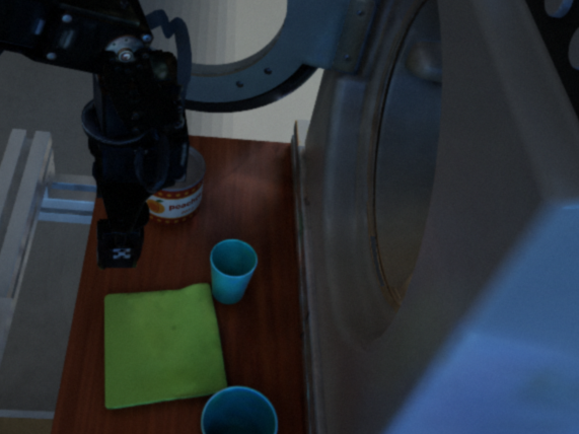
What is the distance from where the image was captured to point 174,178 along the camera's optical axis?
43.3 centimetres

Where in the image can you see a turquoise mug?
[251, 427]

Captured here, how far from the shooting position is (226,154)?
2.519 feet

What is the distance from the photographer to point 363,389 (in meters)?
0.449

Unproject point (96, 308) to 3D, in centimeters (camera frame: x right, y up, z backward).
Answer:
(-17.1, -8.1, -61.9)

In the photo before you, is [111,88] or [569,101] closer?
[569,101]

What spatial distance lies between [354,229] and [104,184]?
25.2 cm

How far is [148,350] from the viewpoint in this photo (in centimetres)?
59.5

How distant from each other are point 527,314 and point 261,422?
313mm

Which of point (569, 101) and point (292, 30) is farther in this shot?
point (292, 30)

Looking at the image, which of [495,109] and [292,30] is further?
[292,30]

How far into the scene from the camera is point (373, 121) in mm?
606

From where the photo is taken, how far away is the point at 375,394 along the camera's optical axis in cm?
42.3

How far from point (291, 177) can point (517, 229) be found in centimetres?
50.8

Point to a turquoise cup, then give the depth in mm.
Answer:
(231, 259), 643 mm

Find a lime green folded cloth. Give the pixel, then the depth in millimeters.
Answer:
(157, 345), 600 millimeters

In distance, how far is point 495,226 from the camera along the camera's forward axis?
28.2cm

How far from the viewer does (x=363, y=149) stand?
2.015 ft

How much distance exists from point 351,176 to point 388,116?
2.48 inches

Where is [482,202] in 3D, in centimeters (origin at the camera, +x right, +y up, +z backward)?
(8.1, 0.6, -29.5)
